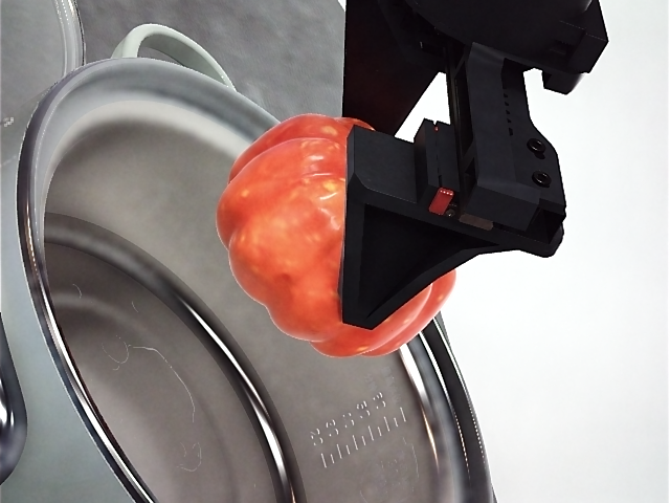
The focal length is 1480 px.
What's the spatial distance between the spot at pixel (x=585, y=284) and the spot at pixel (x=626, y=193) in inches? Leave out the unit.
2.4

The spot at pixel (x=626, y=193) — depth in inches? Leave out the unit.
35.5

Along the viewing direction, how far away is the spot at pixel (x=165, y=490) in inches? Leave out the unit.
22.4

What is the depth value of the spot at pixel (x=585, y=284) in inches? Leave out the unit.
35.4

Let me know whether the spot at pixel (x=352, y=330) is farther from the camera than 40 inches. True or false?
False.

Any idea how far the spot at pixel (x=352, y=330) is from the spot at pixel (x=316, y=64) in inches? Leave out the unit.
22.4

Tell me how far into the scene the spot at pixel (x=316, y=64) sits, measured from the camera. Measure in inches. Leave out the unit.
39.8

